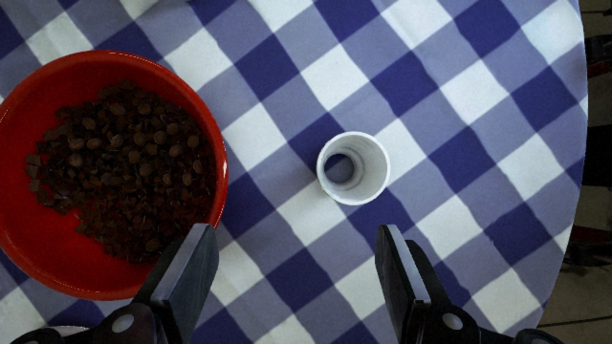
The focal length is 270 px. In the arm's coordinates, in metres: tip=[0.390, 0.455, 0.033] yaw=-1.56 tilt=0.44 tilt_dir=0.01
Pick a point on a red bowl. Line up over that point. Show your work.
Red bowl: at (50, 88)
Going straight down, the gripper lands at: (300, 200)
Offset right in the image ≈ -0.169 m
Offset up in the image ≈ 0.081 m
Image right, in the arm's axes = (cos(yaw), sin(yaw)) = (cos(-1.56), sin(-1.56)) = (0.011, -1.000)
Image up, in the arm's axes = (-sin(yaw), cos(yaw)) = (1.000, 0.011)
Move = offset right × image right + offset up × image up = -0.169 × (0.011, -1.000) + 0.081 × (1.000, 0.011) = (0.079, 0.170) m
New position = tip + move = (0.390, 0.455) + (0.079, 0.170) = (0.469, 0.625) m
Length of the move = √(0.079² + 0.170²) = 0.187 m
Lined up already (within 0.02 m)? 0.187 ≥ 0.02, so no
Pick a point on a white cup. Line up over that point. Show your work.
White cup: at (370, 151)
Going straight down, the gripper lands at: (300, 200)
Offset right in the image ≈ 0.047 m
Offset up in the image ≈ 0.038 m
Image right, in the arm's axes = (cos(yaw), sin(yaw)) = (cos(-1.56), sin(-1.56)) = (0.011, -1.000)
Image up, in the arm's axes = (-sin(yaw), cos(yaw)) = (1.000, 0.011)
Move = offset right × image right + offset up × image up = 0.047 × (0.011, -1.000) + 0.038 × (1.000, 0.011) = (0.039, -0.047) m
New position = tip + move = (0.390, 0.455) + (0.039, -0.047) = (0.429, 0.408) m
Length of the move = √(0.039² + (-0.047)²) = 0.061 m
Lined up already (within 0.02 m)? 0.061 ≥ 0.02, so no
